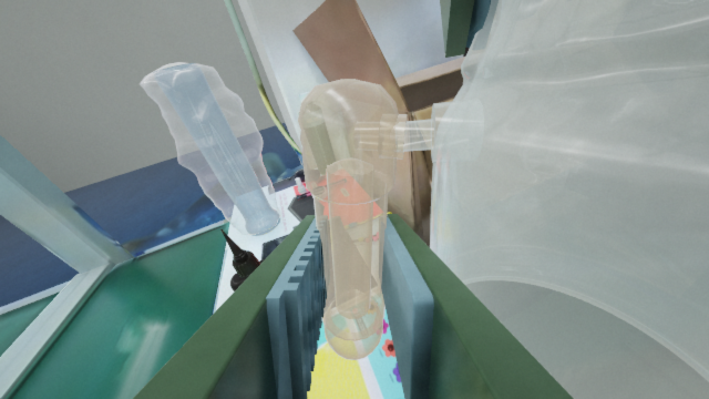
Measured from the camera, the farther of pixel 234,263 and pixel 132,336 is pixel 132,336.
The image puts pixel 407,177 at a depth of forty-six centimetres.
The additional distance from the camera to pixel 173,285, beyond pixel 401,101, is ten centimetres.
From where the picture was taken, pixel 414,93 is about seventy-six centimetres away.
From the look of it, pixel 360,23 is twenty-nine centimetres from the camera.
